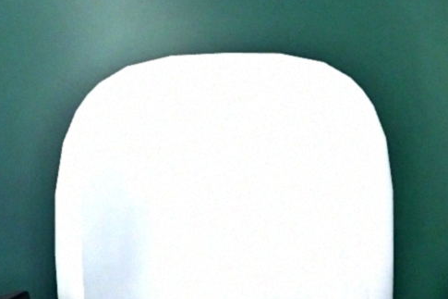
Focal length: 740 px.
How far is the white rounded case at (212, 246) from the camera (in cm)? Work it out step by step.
Physical size ~ 6.5 cm
Endpoints: (55, 246), (393, 246)
Size in pixels = 393 - 55 = 338 px
Distance = focal length * physical size / size in pixels = 740 * 6.5 / 338 = 14.2 cm
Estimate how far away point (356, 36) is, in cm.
15.7
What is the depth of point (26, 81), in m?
0.158
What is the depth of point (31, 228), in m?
0.160
